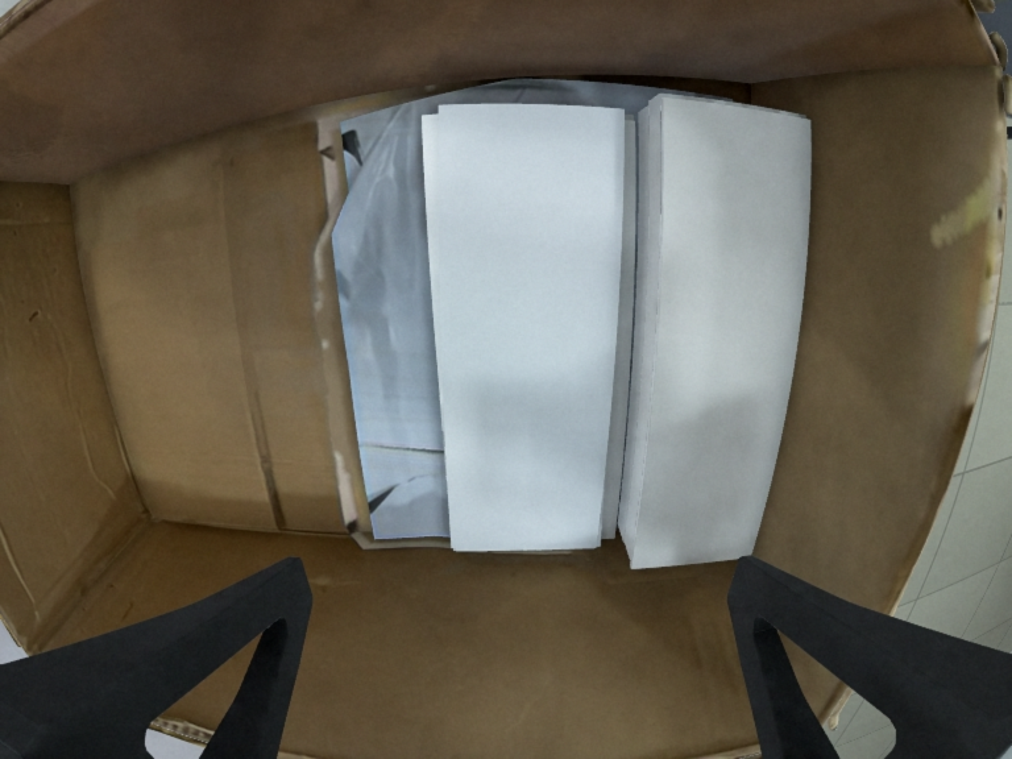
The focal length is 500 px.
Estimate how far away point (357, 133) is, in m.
0.250
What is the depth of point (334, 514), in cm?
35.2
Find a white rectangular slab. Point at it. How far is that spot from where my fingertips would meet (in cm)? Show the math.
Where the fingertips would meet: at (520, 589), depth ≈ 10.4 cm
White rectangular slab: at (548, 169), depth ≈ 24.2 cm
Forward = object depth - fingertip depth = 24.2 - 10.4 = 13.8 cm
Right of the fingertips ≈ 1.9 cm
Down from the fingertips ≈ -15.4 cm
Distance = sqrt(forward^2 + right^2 + down^2) = sqrt(13.8^2 + 1.9^2 + (-15.4)^2) = 20.8 cm
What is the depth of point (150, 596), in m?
0.287
